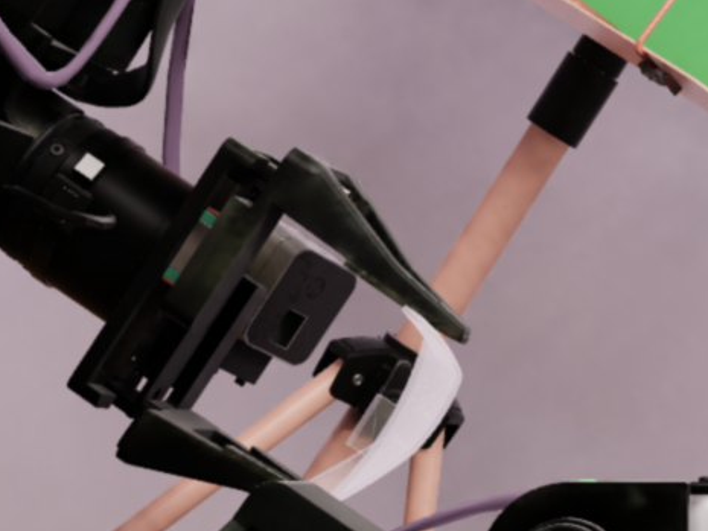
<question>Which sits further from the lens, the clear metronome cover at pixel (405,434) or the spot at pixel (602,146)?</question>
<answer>The spot at pixel (602,146) sits farther back.</answer>
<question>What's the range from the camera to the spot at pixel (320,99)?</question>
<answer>The spot at pixel (320,99) sits about 1.85 metres away.</answer>
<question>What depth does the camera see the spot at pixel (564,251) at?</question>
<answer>The depth is 1.84 metres.</answer>
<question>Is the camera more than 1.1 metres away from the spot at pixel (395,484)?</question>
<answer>Yes</answer>
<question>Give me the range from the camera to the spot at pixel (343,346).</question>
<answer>Somewhere near 1.46 metres.</answer>
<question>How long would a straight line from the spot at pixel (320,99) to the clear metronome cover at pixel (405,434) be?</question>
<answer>Approximately 0.65 metres.</answer>
